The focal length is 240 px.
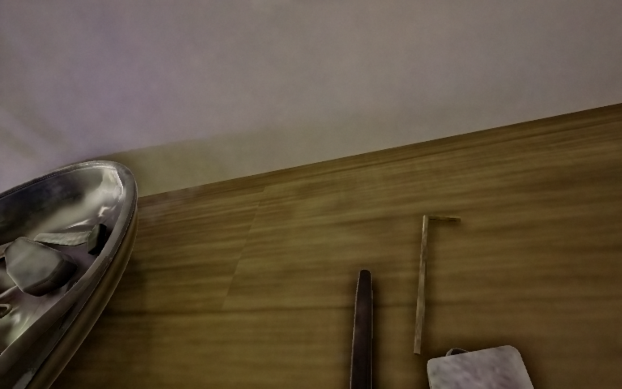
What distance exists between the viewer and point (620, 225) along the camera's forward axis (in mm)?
102

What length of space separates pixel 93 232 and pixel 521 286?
27.6 centimetres

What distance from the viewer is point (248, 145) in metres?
0.203

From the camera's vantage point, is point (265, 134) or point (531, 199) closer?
point (531, 199)

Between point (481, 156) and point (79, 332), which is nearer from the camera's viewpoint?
point (79, 332)

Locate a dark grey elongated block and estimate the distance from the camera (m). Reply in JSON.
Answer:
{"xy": [48, 273], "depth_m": 0.159}

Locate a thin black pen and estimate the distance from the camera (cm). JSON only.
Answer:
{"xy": [363, 303], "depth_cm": 10.1}

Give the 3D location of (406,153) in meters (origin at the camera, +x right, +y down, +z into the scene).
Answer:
(0.073, -0.031, 0.181)

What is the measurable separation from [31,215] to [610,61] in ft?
1.551

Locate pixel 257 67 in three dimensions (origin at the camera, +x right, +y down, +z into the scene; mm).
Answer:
(-36, -86, 161)

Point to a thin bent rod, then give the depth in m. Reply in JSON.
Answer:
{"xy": [440, 217], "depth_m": 0.127}

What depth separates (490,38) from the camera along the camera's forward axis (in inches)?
5.49

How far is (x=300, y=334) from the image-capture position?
4.20 inches

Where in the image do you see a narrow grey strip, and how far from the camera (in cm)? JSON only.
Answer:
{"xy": [69, 237], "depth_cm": 20.3}

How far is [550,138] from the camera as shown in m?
0.150

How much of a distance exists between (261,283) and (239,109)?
0.128 m

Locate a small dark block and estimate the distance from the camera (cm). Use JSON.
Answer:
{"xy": [95, 241], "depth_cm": 18.0}

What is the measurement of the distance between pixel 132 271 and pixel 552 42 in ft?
1.011

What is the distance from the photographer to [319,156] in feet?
0.670

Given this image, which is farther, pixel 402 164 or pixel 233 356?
pixel 402 164

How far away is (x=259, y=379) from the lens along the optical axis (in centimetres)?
9.8

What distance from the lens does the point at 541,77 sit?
151 mm
